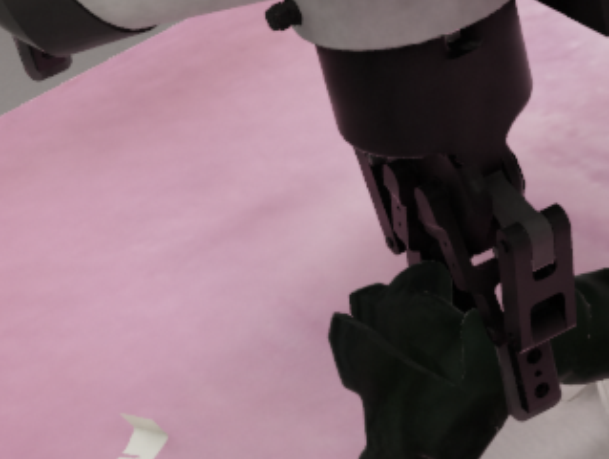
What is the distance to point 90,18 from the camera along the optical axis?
64.6cm

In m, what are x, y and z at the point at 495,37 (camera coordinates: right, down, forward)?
(0.068, -0.068, 0.760)

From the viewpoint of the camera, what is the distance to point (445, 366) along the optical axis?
82.1 cm

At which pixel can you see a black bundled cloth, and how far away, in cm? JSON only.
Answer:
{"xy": [417, 410], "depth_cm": 82.6}

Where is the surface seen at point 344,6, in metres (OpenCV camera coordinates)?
(0.014, -0.077, 0.739)

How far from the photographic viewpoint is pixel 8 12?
0.641 m

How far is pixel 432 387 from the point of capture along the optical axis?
0.821 metres

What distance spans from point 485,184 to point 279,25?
9.4cm

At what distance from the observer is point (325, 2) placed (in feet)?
2.436

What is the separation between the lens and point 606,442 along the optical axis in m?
0.905

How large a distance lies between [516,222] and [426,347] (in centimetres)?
8.7

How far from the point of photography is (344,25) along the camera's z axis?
0.743 meters

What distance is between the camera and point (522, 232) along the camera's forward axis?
0.757m

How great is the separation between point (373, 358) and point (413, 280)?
35 mm

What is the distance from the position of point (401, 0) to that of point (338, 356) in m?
0.177
